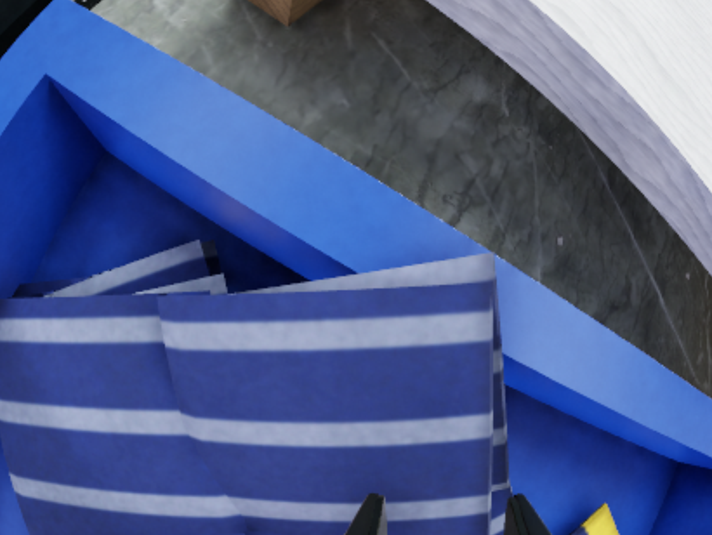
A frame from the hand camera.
Distance from camera: which is greater, the spot at (648, 508) or the spot at (47, 178)?
Answer: the spot at (648, 508)
Quick one: depth of the spot at (499, 454) in cm?
Answer: 10.7 centimeters
Range to the spot at (608, 176) in cm?
Answer: 18.9 centimeters
